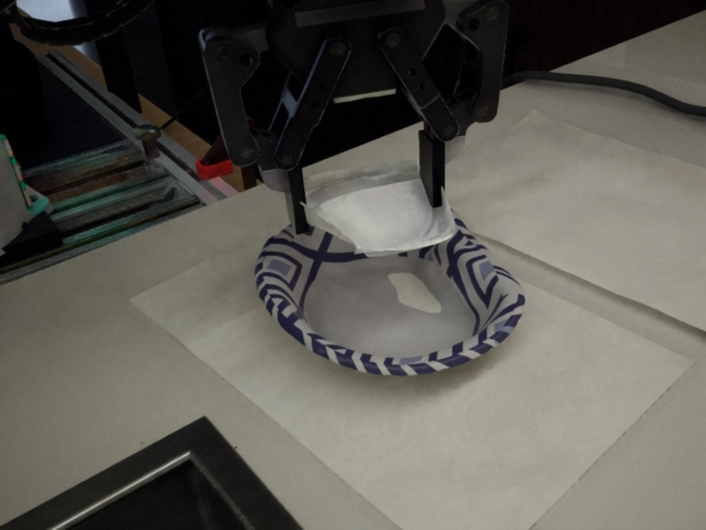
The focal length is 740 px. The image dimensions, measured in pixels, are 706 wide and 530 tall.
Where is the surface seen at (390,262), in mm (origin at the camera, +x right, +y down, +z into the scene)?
(24, -1, 476)

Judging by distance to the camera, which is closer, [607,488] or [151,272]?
[607,488]

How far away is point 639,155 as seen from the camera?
22.91 inches

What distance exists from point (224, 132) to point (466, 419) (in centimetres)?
17.8

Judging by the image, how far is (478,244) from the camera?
43.1 cm

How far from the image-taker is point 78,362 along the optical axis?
423 millimetres

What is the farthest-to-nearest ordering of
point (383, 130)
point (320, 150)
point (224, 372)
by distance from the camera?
point (320, 150) → point (383, 130) → point (224, 372)

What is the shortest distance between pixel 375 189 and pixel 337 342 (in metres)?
0.09

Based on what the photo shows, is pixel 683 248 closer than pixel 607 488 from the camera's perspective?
No

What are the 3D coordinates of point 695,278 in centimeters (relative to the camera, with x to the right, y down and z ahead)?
(20.5, 0.8, 44.5)

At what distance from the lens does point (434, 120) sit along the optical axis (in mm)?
361

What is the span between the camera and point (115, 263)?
0.51m

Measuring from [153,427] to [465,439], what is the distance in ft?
0.51

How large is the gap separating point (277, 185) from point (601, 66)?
1.720 ft

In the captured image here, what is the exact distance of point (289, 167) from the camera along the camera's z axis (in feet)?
1.16

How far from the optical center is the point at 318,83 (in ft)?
1.09

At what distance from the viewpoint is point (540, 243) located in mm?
488
